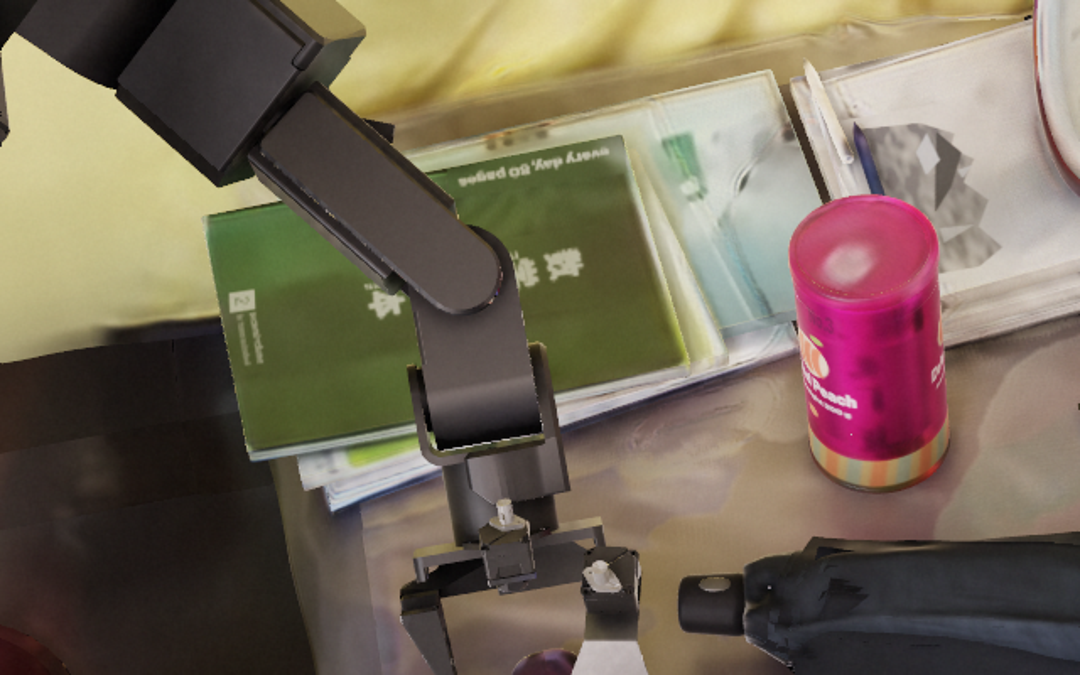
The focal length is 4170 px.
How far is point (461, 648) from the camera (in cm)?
230.1
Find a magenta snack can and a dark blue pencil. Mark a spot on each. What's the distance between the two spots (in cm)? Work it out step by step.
Magenta snack can: at (891, 431), depth ≈ 230.7 cm
Dark blue pencil: at (861, 140), depth ≈ 248.0 cm
Offset in the image plane ≈ 16.9 cm
Depth offset = 248.0 - 230.7 = 17.3 cm
Total distance = √(offset in the image plane² + depth offset²) = √(16.9² + 17.3²) = 24.2 cm
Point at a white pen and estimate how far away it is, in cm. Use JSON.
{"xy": [824, 103], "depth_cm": 250.8}
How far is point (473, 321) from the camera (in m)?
2.205
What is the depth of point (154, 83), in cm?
222.3
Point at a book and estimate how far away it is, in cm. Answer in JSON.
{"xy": [993, 329], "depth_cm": 241.0}
